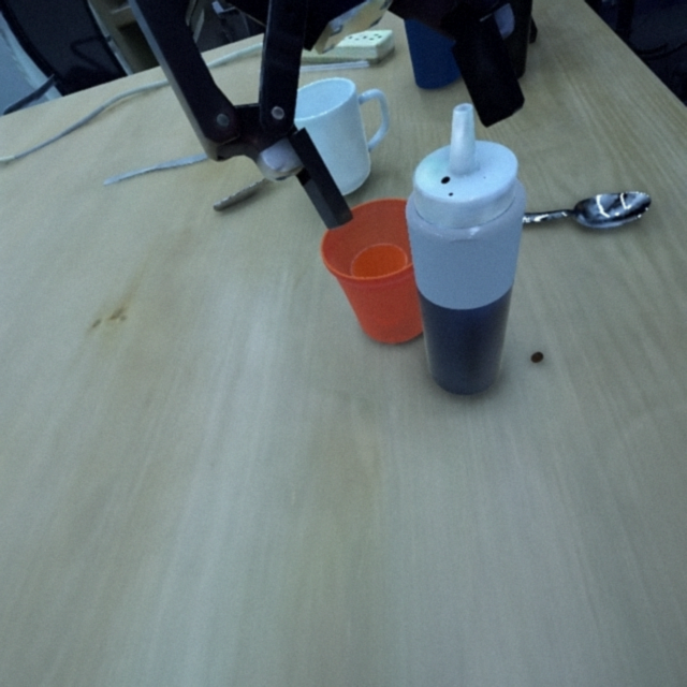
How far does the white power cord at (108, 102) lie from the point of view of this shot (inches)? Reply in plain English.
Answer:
Depth: 30.8 inches.
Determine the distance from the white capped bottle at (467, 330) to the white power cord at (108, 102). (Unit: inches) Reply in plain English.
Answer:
Approximately 37.1 inches.
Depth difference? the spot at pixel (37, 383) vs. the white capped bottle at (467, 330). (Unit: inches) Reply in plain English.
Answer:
7.2 inches farther.
